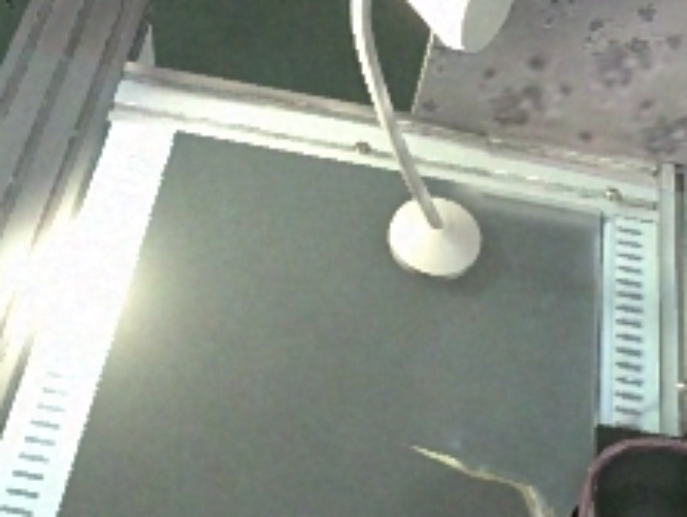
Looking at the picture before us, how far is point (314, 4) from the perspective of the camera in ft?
6.256

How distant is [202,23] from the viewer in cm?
185.6

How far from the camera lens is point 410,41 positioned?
1.884 metres

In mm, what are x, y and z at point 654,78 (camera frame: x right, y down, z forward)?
(215, -125, 720)

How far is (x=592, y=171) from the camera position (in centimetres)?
78.4

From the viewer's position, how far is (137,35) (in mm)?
814

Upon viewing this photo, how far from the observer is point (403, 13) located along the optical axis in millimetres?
1918

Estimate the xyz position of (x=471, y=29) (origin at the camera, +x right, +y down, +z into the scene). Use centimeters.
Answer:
(6.7, -11.9, 53.8)

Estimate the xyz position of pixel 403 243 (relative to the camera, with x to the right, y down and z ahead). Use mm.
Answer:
(41, -11, 714)

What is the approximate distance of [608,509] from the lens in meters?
0.641

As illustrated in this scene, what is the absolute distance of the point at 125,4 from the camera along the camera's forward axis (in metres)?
0.834

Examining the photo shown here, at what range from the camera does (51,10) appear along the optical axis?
81.1 cm
